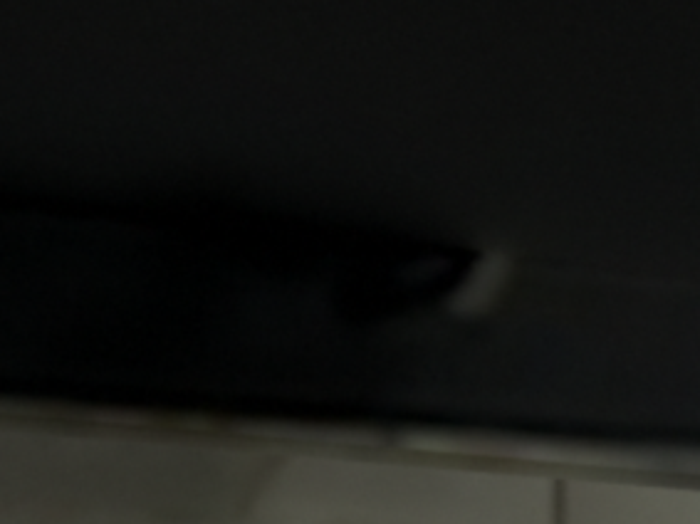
Q1. Please tell me the depth of the spot at (476, 317) as seen from the camera. Tell me briefly.
A1. Around 73.6 cm.

Q2. Need depth of the spot at (515, 337) from the camera. Tell me briefly.
A2. Maybe 73.3 cm.

Q3. I'd like to know which is nearer the camera: the spot at (587, 428) or the spot at (696, 55). Answer in a sentence.
A3. The nearer one is the spot at (587, 428).

Q4. Between the spot at (535, 119) and the spot at (567, 381), what's the distance? Tell me briefly.
A4. About 18.3 cm.

Q5. I want to know how far the spot at (696, 55) is from the spot at (476, 317). Tell me briefly.
A5. Roughly 26.7 cm in a straight line.

Q6. What distance is the spot at (535, 119) from the camera at? Tell me briefly.
A6. 80.2 cm, roughly.

